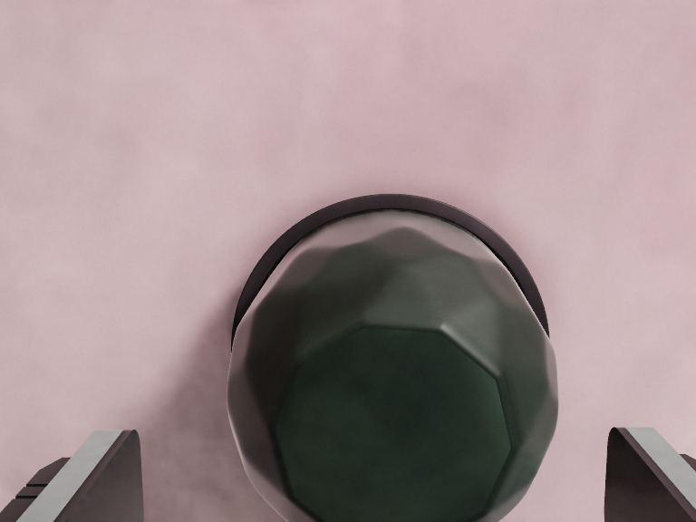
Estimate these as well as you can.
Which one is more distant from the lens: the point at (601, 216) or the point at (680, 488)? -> the point at (601, 216)
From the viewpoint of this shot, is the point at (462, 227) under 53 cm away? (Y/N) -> Y
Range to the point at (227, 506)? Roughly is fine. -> 24 cm
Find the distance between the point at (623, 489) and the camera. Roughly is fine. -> 14 cm
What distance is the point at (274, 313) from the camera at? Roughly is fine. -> 16 cm
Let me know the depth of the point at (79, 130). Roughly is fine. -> 22 cm
